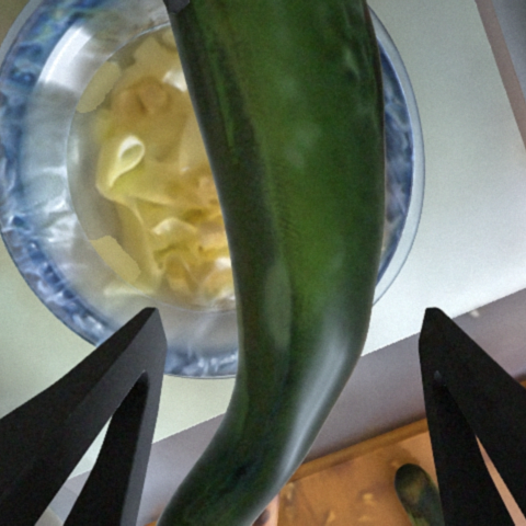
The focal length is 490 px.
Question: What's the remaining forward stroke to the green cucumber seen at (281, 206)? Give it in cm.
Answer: 2.2 cm ahead.

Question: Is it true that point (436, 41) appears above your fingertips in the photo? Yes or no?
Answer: Yes.

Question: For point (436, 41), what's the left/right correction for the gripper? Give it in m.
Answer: 0.080 m right to line up with point (436, 41).

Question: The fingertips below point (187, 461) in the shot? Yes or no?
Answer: No.

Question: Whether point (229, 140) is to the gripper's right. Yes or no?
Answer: no

